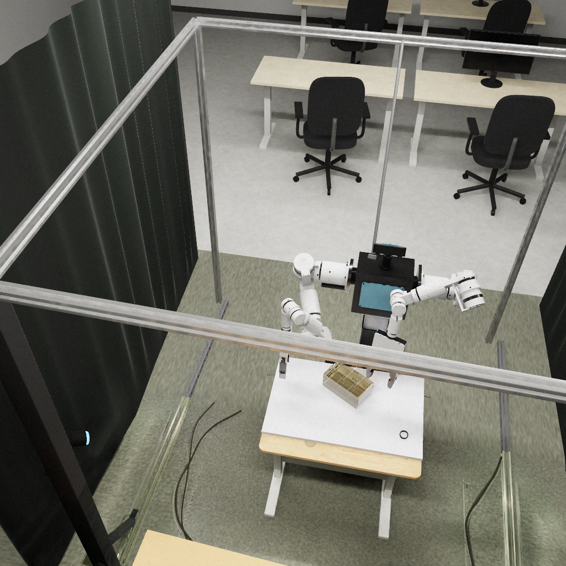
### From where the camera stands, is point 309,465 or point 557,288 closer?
Point 309,465, by the look of it.

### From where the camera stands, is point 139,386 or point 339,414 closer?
Point 339,414, by the look of it.

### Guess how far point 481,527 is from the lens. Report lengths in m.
Depth: 3.26 m.

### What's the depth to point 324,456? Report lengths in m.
I'd estimate 2.93 m.

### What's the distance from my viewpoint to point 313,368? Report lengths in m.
3.30 m or so.

